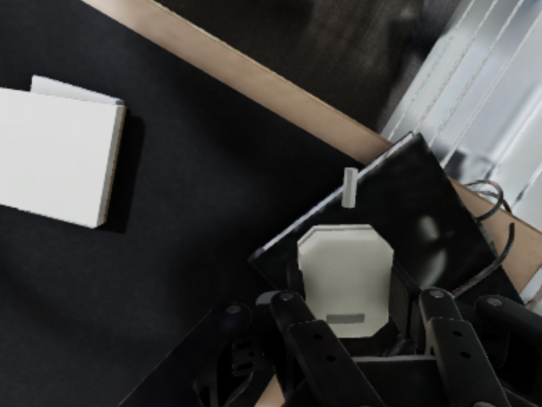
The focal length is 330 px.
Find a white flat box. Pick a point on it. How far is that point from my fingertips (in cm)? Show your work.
Where the fingertips would meet: pixel (340, 275), depth ≈ 17.0 cm
White flat box: pixel (67, 136), depth ≈ 20.6 cm
Forward = object depth − fingertip depth = 20.6 − 17.0 = 3.6 cm
Right of the fingertips ≈ -16.4 cm
Down from the fingertips ≈ -7.6 cm
Distance = √(forward² + right² + down²) = √(3.6² + (-16.4)² + (-7.6)²) = 18.4 cm
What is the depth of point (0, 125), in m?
0.20
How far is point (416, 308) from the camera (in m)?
0.13
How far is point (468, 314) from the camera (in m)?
0.12
